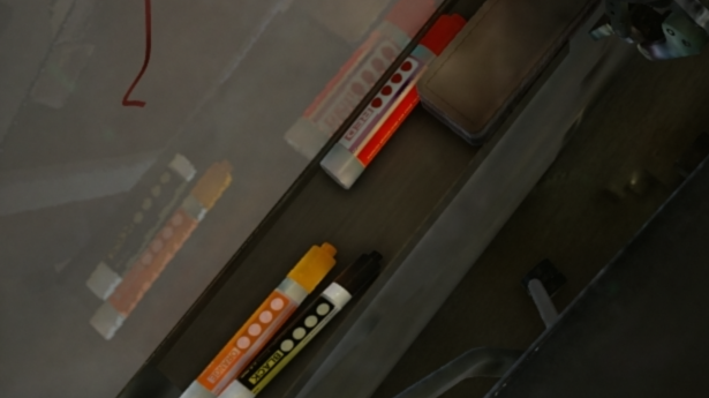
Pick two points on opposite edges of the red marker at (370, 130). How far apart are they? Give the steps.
True size ≈ 9.9 cm
Edges: (332, 178), (432, 53)
Size in pixels = √((432 − 332)² + (178 − 53)²) = 160 px
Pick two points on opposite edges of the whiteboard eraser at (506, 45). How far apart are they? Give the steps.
True size ≈ 5.3 cm
Edges: (472, 17), (539, 73)
Size in pixels = √((539 − 472)² + (73 − 17)²) = 87 px
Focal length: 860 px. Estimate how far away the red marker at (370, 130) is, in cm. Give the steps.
Depth = focal length × true size / size in pixels = 860 × 9.9 / 160 = 53.2 cm
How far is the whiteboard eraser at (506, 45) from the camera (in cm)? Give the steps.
Depth = focal length × true size / size in pixels = 860 × 5.3 / 87 = 52.4 cm
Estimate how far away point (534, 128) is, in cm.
109.3
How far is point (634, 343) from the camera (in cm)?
62.6
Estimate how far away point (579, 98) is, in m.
1.25
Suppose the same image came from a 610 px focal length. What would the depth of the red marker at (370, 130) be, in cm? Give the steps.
Depth = focal length × true size / size in pixels = 610 × 9.9 / 160 = 37.7 cm
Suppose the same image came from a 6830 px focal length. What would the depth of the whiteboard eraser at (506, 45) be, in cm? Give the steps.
Depth = focal length × true size / size in pixels = 6830 × 5.3 / 87 = 416.1 cm
